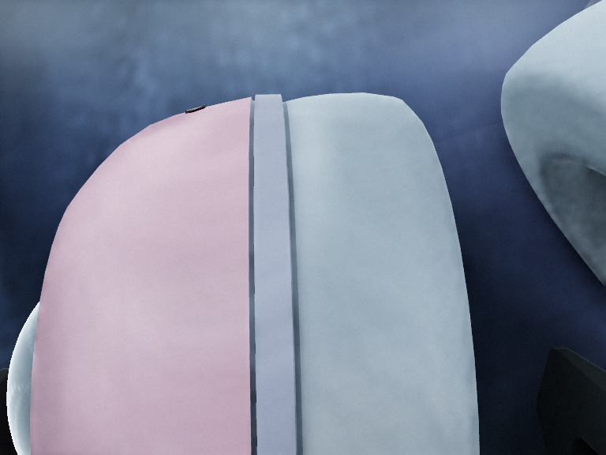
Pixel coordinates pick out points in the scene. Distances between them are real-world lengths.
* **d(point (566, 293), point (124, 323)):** 11.5 cm
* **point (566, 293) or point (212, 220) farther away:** point (566, 293)
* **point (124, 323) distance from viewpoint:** 7.2 cm
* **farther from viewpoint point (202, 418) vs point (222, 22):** point (222, 22)
